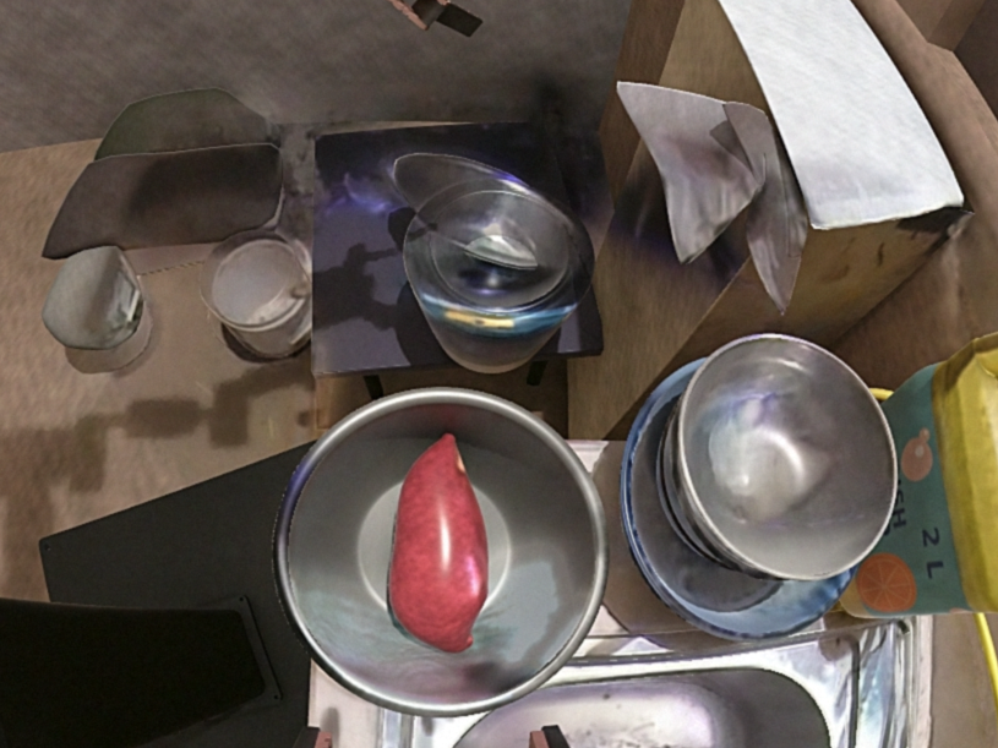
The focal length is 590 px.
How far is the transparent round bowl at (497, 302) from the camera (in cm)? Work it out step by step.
Actual span ≈ 33.0 cm
Opposite edges: (488, 165), (513, 369)
Apparent span = √((513 − 488)² + (369 − 165)²) = 206 px
Distance = focal length × actual span / apparent span = 590 × 33.0 / 206 = 94.5 cm
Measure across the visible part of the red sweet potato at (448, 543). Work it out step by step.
Actual span ≈ 4.1 cm
Opposite edges: (394, 539), (487, 546)
Apparent span = √((487 − 394)² + (546 − 539)²) = 93 px
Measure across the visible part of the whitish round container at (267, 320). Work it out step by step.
Actual span ≈ 29.7 cm
Opposite edges: (220, 243), (307, 341)
Apparent span = √((307 − 220)² + (341 − 243)²) = 131 px
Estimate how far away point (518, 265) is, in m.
0.874
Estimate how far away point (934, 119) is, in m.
0.355
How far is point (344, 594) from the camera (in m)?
0.262
